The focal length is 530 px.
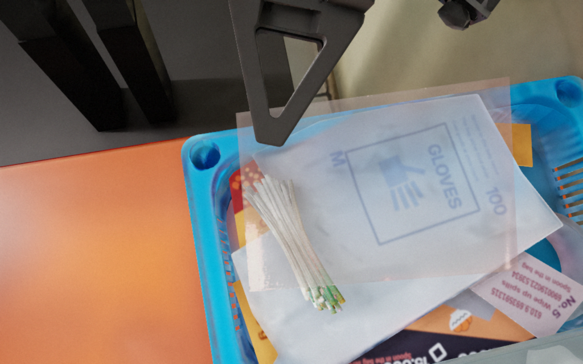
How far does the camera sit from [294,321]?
13.71 inches

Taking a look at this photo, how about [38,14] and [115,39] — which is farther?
[115,39]

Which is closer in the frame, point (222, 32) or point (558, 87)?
point (558, 87)

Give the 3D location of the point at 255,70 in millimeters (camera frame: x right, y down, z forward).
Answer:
(-18, -56, 270)

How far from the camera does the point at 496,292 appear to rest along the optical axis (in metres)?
0.373

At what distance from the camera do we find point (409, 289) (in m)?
0.365

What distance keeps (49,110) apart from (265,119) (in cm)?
83.7

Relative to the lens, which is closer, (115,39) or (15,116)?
(115,39)

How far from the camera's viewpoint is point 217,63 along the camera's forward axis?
1.032m

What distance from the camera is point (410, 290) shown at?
365 millimetres

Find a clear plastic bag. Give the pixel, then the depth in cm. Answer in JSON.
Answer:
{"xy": [348, 168], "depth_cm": 29.0}

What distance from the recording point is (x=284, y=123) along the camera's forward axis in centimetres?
28.0

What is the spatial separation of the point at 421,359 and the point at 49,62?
601mm

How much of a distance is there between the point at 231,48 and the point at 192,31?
83 millimetres

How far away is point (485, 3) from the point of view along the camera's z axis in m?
0.270

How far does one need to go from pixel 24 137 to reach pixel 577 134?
907 mm

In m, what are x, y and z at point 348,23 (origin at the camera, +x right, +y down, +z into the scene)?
(0.027, -0.077, 0.257)

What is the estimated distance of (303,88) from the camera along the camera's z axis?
274mm
